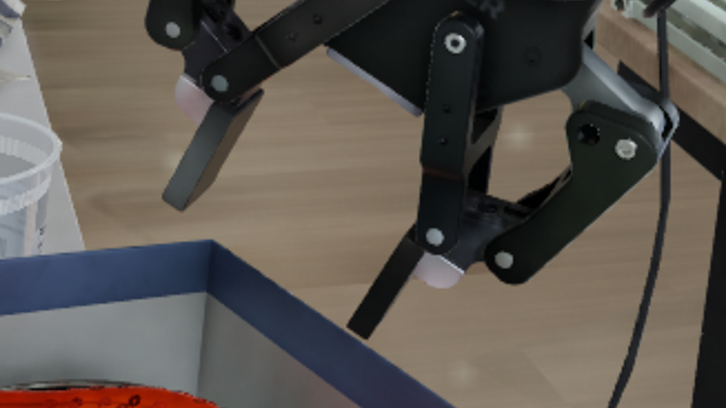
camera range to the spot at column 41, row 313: 67.8 cm
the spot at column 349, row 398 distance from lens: 63.8 cm
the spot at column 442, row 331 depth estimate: 233.4 cm
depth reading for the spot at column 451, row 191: 43.7 cm
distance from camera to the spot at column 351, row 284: 246.5 cm
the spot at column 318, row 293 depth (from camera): 243.1 cm
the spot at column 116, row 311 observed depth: 69.6 cm
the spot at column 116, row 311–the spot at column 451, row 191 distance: 29.1 cm
